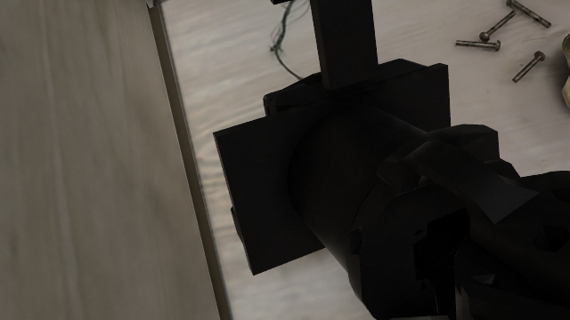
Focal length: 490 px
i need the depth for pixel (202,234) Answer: 318 millimeters
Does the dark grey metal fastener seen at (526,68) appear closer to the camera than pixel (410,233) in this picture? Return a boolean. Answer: False
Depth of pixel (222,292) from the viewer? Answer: 298 millimeters
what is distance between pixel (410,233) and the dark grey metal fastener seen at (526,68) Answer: 231 millimeters
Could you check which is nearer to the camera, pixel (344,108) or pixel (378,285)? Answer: Pixel (378,285)
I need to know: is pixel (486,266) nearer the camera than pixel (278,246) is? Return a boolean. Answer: True
